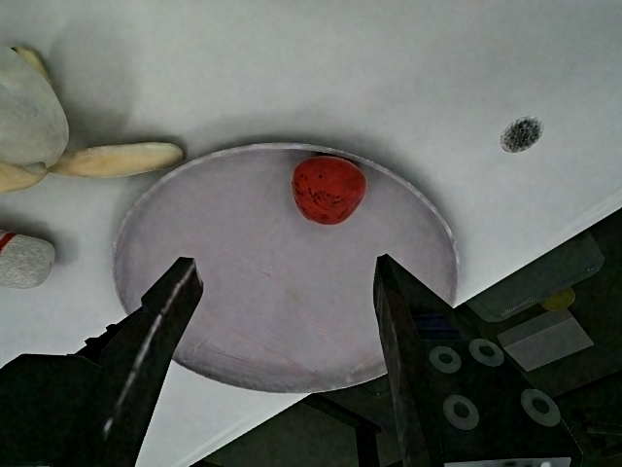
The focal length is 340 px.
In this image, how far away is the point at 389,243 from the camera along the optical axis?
0.26 m

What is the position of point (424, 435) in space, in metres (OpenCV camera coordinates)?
(0.021, 0.038, 0.064)

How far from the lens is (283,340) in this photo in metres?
0.33

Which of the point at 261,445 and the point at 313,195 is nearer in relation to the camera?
the point at 313,195

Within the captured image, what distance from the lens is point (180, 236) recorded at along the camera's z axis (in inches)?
10.00

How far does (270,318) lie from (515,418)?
25.6 centimetres

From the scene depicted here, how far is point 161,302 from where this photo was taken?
3.66 inches

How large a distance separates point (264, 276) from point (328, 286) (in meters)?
0.05

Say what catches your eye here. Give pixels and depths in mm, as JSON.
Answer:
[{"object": "red strawberry", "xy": [330, 200], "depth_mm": 192}]

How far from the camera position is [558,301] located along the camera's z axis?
107.7 centimetres

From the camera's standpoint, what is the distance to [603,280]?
1094mm

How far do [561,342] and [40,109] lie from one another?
1488 millimetres

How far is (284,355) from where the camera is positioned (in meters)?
0.34

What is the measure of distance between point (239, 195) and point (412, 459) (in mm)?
192

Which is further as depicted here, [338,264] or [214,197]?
[338,264]

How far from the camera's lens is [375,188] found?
0.23m

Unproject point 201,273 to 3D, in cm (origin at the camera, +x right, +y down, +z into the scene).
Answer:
(-8.8, 3.2, 27.6)

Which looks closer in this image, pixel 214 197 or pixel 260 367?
pixel 214 197
